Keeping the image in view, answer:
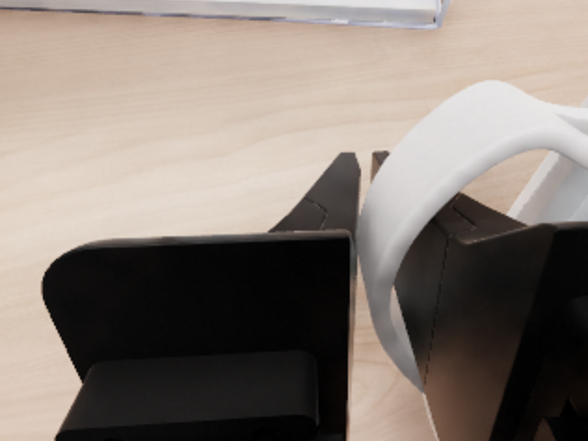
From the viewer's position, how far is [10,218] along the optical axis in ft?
0.659

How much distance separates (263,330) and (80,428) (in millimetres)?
18

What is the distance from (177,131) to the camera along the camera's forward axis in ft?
0.687

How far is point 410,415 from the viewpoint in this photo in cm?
16.6

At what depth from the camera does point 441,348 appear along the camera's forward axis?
0.229 feet

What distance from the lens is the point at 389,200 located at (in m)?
0.072

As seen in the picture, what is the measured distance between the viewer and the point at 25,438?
0.174 metres

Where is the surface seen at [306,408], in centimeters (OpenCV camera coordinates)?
(0.2, 1.7, 4.2)

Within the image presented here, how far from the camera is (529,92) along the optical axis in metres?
0.205

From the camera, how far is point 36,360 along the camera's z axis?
0.182m

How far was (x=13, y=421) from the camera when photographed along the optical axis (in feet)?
0.579

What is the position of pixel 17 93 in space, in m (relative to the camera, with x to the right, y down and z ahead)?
(-0.132, -0.066, 0.221)

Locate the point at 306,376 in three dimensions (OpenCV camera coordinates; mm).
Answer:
(2, 15, 45)
